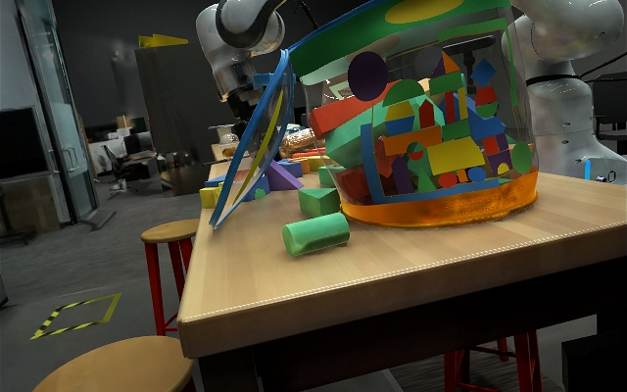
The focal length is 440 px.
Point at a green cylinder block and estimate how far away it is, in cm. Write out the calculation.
Pixel: (317, 237)
Edges: (284, 242), (348, 225)
Size in the image = √((348 − 284)² + (242 − 225)²) = 66 px
Physical size ≈ 7.9 cm
Distance = focal length × physical size / size in the image = 440 × 7.9 / 66 = 52.7 cm
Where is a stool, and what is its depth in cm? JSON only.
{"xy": [163, 233], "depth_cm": 208.2}
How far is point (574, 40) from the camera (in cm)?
77.3
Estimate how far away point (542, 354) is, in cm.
191.0
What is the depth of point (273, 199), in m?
0.865
